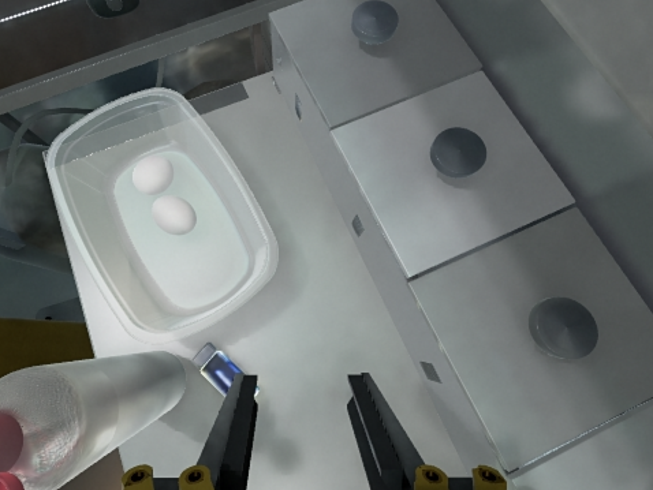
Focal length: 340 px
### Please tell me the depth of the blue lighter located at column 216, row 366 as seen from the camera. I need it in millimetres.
345

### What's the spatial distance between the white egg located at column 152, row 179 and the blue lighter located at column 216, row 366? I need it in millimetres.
215

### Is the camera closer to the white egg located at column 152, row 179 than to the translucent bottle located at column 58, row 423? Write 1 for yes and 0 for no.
0

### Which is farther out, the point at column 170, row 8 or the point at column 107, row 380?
point at column 170, row 8

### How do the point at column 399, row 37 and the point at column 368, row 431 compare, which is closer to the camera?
point at column 368, row 431

